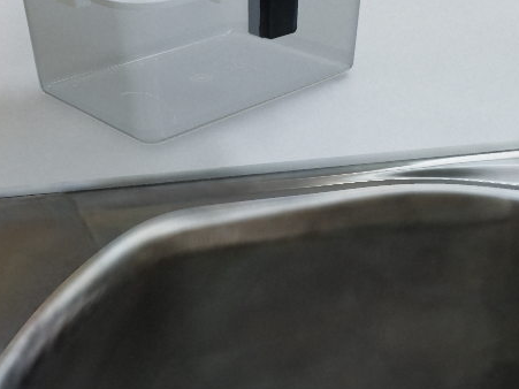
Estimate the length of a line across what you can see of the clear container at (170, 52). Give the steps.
Actual size ≈ 18.7 cm
Edge pixels: (33, 57), (360, 4)
Size in pixels = sqrt((360 - 33)^2 + (57 - 4)^2) = 331 px
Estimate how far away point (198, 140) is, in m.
0.369
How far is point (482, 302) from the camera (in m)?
0.370
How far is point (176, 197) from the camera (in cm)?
31.8
